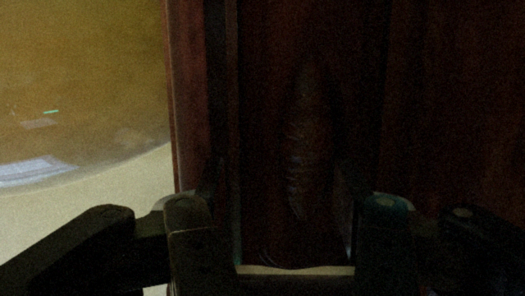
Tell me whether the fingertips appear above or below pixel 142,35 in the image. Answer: below
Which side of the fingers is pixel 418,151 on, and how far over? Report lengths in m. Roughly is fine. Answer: right by 0.07 m
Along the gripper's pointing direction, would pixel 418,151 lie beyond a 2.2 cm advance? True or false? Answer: true
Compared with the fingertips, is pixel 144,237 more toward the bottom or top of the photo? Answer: bottom
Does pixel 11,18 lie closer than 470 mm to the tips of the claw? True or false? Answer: true
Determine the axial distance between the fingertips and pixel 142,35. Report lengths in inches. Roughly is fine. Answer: 7 in
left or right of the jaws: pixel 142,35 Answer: left
